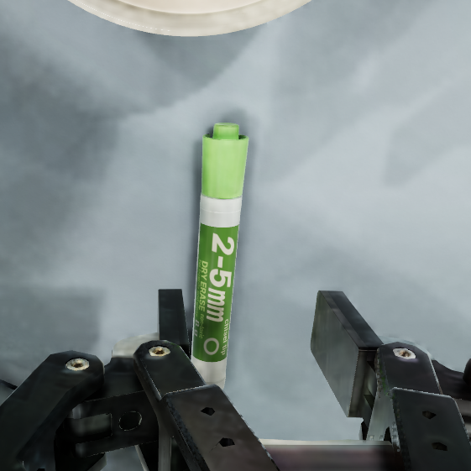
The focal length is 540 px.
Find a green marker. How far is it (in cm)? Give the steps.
Pixel: (206, 343)
Edges: (195, 288), (233, 292)
Apparent size = √((233 − 195)² + (292 − 288)²) = 38 px
Real size ≈ 1.6 cm
Distance from the camera = focal length × real size / apparent size = 540 × 1.6 / 38 = 22.7 cm
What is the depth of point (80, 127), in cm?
21.3
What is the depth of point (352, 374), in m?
0.138
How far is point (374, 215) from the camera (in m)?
0.229
